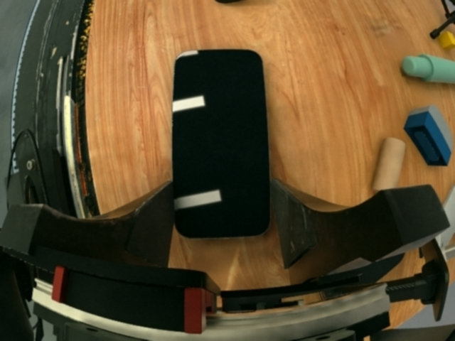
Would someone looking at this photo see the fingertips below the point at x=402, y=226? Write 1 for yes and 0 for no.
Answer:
0
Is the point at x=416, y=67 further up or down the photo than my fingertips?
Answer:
up
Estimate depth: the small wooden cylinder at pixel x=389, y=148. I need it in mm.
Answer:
139 mm
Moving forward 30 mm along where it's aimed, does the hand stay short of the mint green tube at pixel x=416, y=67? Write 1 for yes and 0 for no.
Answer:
1
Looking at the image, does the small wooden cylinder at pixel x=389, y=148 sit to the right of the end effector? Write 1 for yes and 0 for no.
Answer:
1
